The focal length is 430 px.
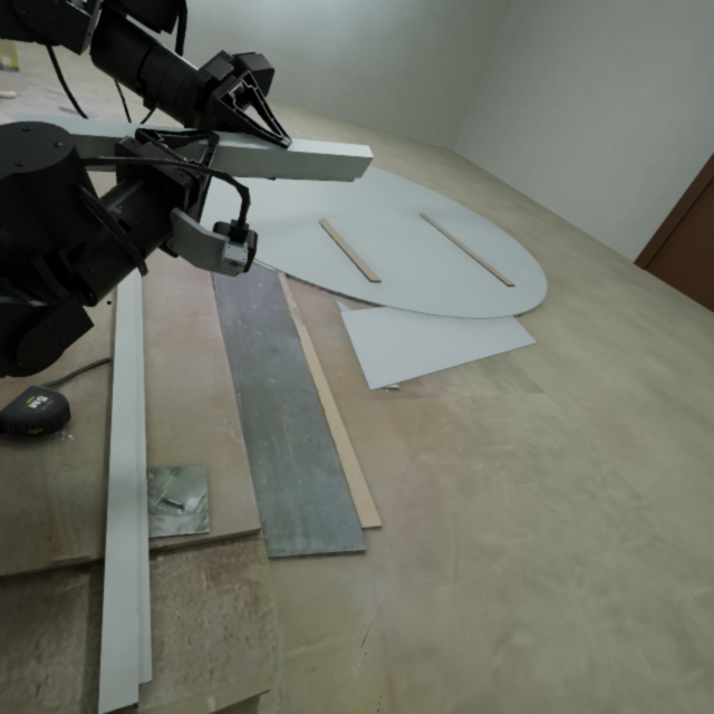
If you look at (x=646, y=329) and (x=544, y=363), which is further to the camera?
(x=646, y=329)

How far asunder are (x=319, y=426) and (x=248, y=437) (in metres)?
0.132

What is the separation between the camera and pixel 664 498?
0.942m

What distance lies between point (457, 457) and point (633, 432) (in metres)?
0.581

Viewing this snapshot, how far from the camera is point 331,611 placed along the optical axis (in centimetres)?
55.6

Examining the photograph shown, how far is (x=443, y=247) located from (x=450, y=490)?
1.248m

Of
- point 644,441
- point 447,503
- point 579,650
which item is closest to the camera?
point 579,650

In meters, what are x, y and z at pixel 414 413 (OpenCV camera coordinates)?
(0.122, 0.119, 0.918)

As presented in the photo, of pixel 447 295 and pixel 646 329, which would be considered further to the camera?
pixel 646 329

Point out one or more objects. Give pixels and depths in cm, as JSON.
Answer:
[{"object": "black tape measure", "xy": [17, 420], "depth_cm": 54.4}, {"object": "long light-tan strip", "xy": [353, 469], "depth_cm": 74.4}, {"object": "long light-grey bar", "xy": [124, 594], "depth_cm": 44.4}]

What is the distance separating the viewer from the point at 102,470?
562 mm

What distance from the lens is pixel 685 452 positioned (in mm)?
1116

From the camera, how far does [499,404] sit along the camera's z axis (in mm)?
1038

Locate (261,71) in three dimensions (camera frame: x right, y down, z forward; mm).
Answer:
(-108, -323, 490)

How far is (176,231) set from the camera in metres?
0.392

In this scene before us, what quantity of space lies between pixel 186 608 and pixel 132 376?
1.175ft

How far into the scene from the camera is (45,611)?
440 millimetres

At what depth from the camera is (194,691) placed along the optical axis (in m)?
0.425
